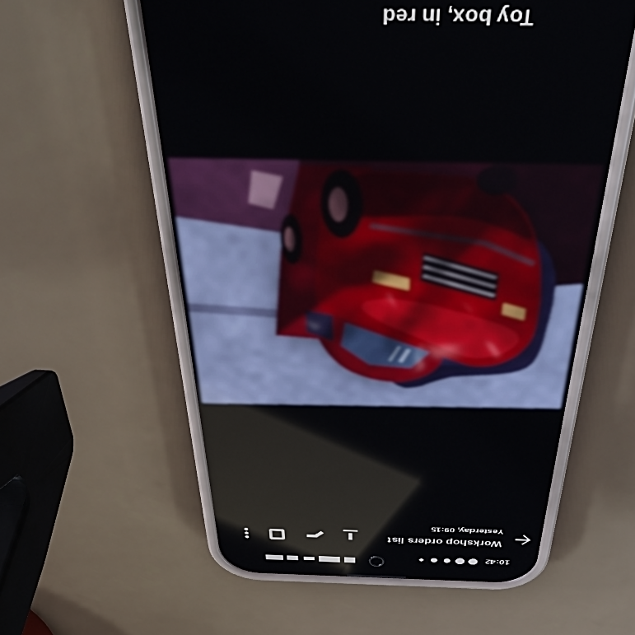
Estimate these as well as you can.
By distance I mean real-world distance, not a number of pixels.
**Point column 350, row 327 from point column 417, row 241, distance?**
That's roughly 2 centimetres.

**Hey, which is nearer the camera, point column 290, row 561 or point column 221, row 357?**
Point column 221, row 357 is the nearer one.

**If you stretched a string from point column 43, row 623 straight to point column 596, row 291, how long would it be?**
~18 centimetres

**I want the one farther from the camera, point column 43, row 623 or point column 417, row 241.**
I think point column 43, row 623.

